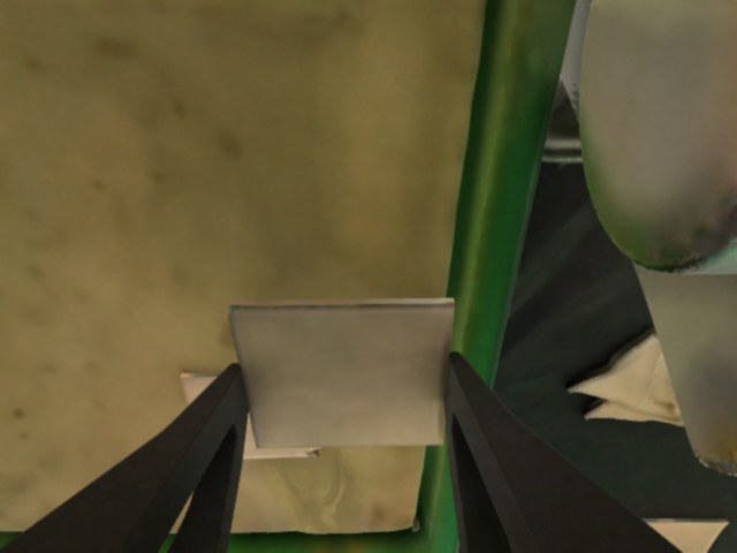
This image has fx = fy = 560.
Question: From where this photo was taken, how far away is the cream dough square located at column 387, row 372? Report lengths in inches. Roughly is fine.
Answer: 5in

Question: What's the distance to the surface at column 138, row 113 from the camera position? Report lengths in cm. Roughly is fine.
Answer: 15cm

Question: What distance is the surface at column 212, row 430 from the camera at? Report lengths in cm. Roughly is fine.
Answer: 11cm

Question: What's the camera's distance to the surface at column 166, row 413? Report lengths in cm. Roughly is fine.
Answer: 22cm

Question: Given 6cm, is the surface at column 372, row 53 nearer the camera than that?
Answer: no

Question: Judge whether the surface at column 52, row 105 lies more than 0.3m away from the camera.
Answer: no

